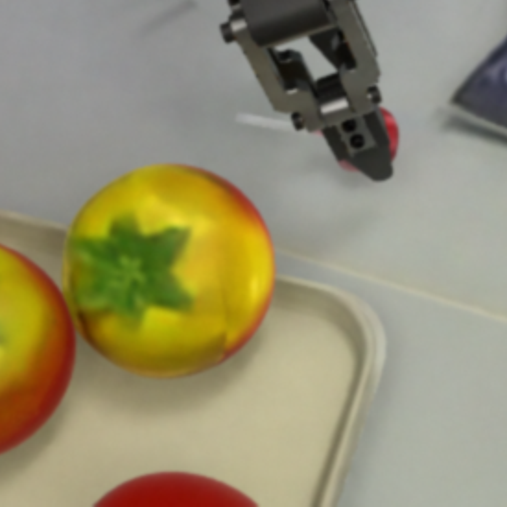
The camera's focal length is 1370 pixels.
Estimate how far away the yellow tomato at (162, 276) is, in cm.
45.7
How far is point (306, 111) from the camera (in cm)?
44.9
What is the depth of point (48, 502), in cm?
45.8
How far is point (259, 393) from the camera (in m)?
0.484
